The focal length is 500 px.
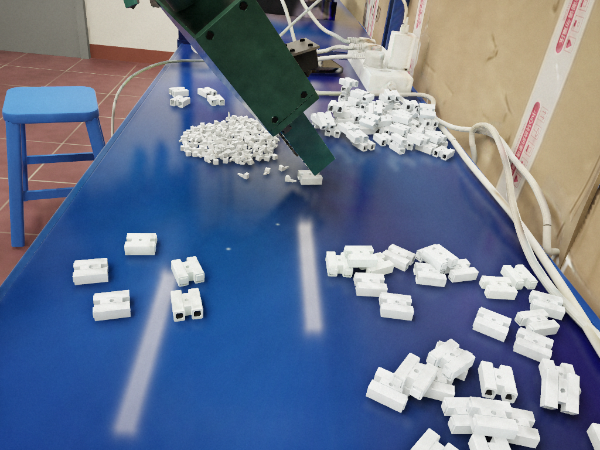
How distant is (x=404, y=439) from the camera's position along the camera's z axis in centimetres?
24.9

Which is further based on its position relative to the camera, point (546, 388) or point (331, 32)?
point (331, 32)

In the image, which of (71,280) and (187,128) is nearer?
(71,280)

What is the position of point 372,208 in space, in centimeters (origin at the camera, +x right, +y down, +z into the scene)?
(6.6, -1.5, 45.1)

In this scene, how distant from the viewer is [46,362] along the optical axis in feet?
0.872

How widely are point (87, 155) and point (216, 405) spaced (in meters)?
1.896

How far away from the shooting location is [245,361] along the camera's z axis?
281 millimetres

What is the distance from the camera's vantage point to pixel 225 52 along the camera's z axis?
31.0 cm

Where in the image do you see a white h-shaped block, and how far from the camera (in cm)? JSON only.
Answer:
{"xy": [302, 176], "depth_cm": 47.4}

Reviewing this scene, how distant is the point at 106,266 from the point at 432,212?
0.282 meters

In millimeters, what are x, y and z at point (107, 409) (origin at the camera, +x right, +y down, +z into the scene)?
(-95, 91, 246)

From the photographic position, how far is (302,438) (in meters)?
0.243

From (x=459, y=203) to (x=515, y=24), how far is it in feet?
0.704

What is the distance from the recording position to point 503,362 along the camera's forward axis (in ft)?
0.991

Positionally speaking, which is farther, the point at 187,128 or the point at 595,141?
the point at 187,128

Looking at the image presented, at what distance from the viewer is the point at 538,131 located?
1.556 feet

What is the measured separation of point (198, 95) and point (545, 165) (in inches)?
17.11

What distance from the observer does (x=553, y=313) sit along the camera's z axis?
340mm
